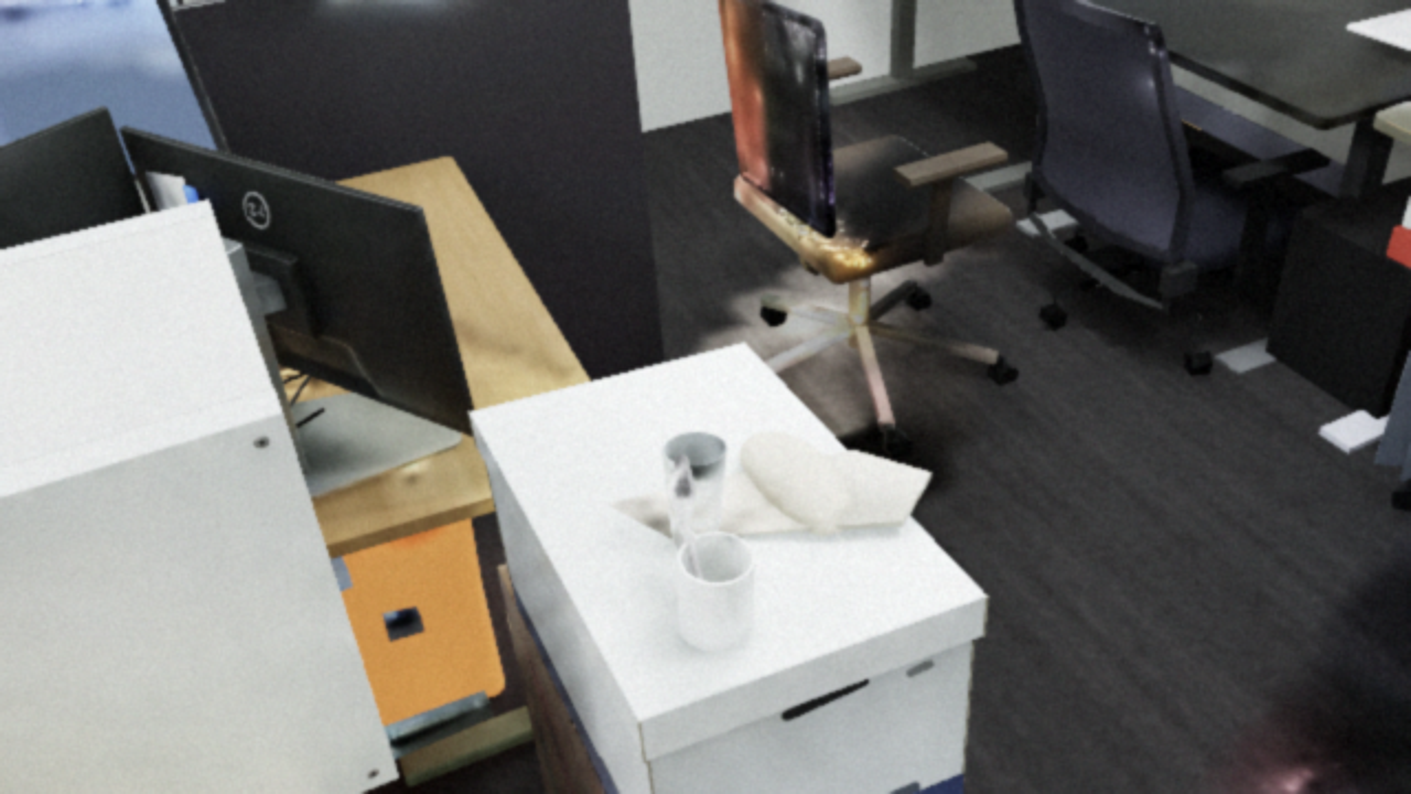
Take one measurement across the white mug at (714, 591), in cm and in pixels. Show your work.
Actual size ≈ 10.2 cm
Opposite edges: (714, 532), (714, 652)
Size in pixels = 652 − 532 = 120 px
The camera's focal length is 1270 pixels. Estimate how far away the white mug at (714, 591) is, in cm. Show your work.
Depth = focal length × actual size / size in pixels = 1270 × 10.2 / 120 = 108.0 cm
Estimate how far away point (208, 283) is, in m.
1.09
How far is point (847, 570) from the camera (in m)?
1.17
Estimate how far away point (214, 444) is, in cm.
91.2
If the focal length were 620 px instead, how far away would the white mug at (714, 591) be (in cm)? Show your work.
Depth = focal length × actual size / size in pixels = 620 × 10.2 / 120 = 52.7 cm
